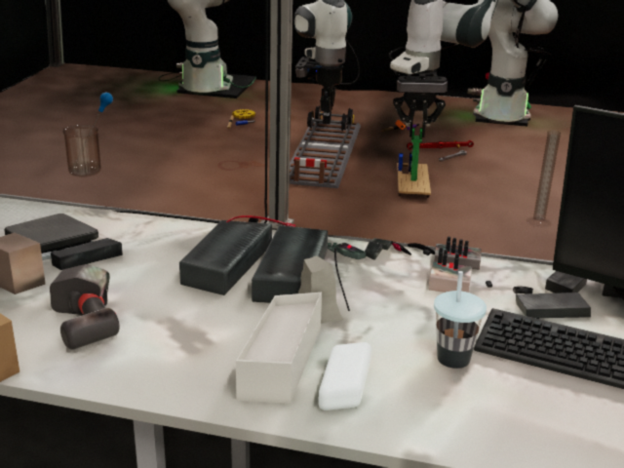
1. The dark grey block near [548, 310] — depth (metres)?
1.69 m
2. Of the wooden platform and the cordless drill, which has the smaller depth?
the cordless drill
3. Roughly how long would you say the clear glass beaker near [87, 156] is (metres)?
0.15 m
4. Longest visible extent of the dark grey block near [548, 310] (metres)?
0.14 m
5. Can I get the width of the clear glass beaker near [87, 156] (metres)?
0.09 m
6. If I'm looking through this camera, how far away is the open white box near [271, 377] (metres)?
1.41 m
